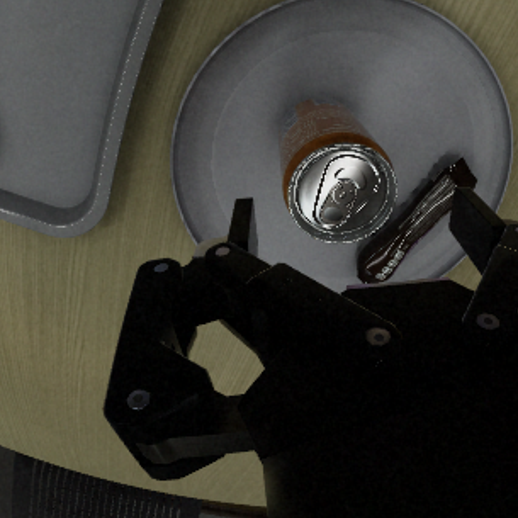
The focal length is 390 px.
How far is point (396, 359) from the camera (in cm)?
7.5
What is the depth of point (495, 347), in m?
0.075
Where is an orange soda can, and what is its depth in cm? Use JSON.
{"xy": [352, 185], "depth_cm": 18.4}
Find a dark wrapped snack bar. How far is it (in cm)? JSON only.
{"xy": [379, 260], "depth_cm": 31.1}
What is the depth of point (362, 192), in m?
0.187
